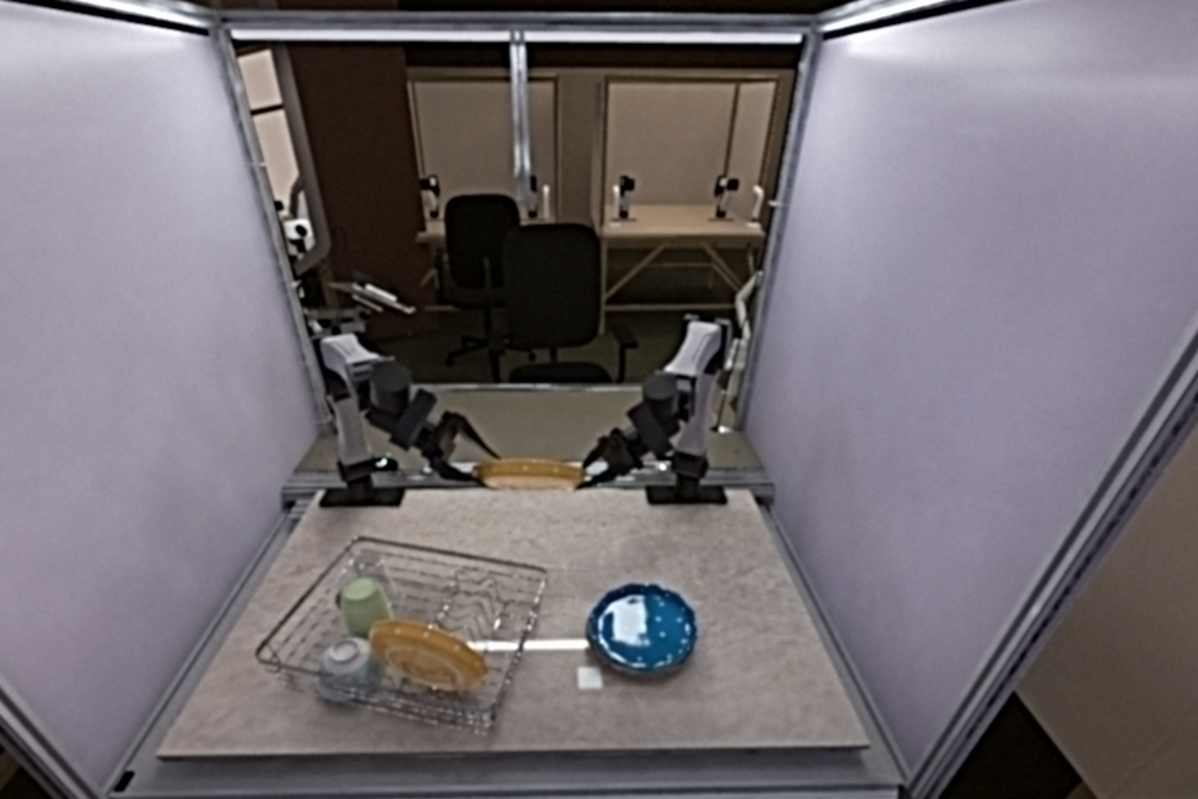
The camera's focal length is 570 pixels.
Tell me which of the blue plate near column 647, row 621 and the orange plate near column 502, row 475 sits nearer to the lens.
The nearer to the camera, of the blue plate near column 647, row 621 and the orange plate near column 502, row 475, is the orange plate.

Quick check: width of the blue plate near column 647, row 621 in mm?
The blue plate near column 647, row 621 has a width of 192 millimeters.

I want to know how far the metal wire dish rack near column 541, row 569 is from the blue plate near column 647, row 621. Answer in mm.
distance from the metal wire dish rack near column 541, row 569 to the blue plate near column 647, row 621 is roughly 219 millimeters

